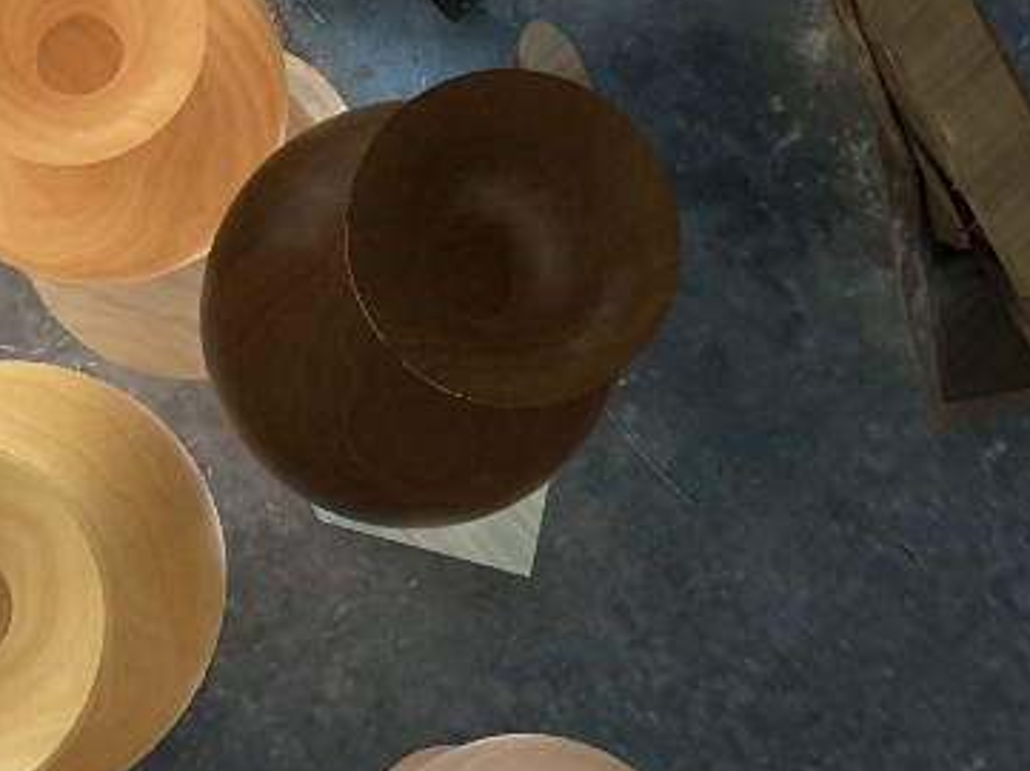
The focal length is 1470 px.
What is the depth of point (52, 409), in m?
1.581
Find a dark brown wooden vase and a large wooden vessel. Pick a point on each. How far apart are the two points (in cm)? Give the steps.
Dark brown wooden vase: pixel (523, 229), depth ≈ 144.0 cm
Large wooden vessel: pixel (138, 104), depth ≈ 142.1 cm
Gap across the image ≈ 39.2 cm
Depth gap = 144.0 − 142.1 = 1.9 cm
Straight-line distance = √(gap across the image² + depth gap²) = √(39.2² + 1.9²) = 39.2 cm
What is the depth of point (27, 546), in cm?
119.2
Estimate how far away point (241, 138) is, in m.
1.797
